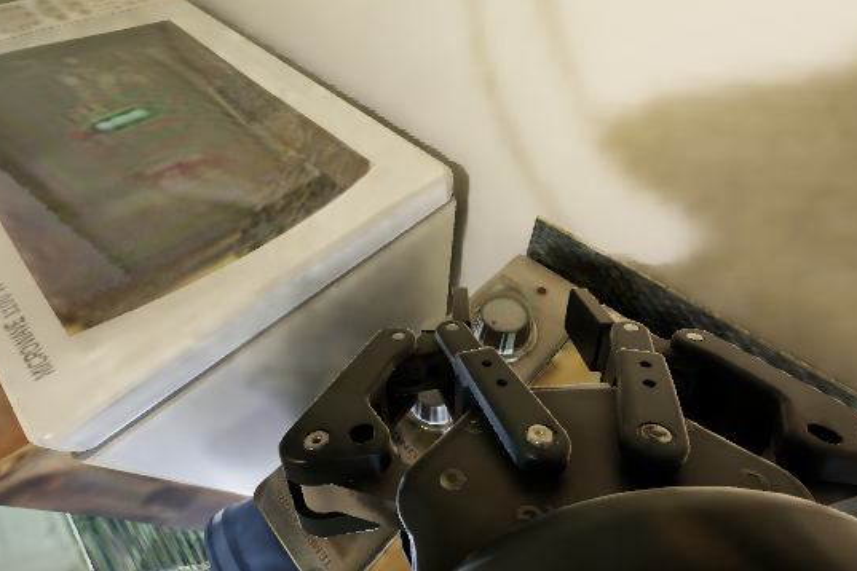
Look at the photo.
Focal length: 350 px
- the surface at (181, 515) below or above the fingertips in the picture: below
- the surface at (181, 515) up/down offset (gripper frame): down by 24 cm
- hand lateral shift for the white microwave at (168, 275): left by 19 cm
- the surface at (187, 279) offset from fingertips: left by 18 cm / up by 0 cm / forward by 3 cm
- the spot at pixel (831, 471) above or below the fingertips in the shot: below
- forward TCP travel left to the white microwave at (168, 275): 3 cm
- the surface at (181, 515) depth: 33 cm
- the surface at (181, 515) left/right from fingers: left by 28 cm
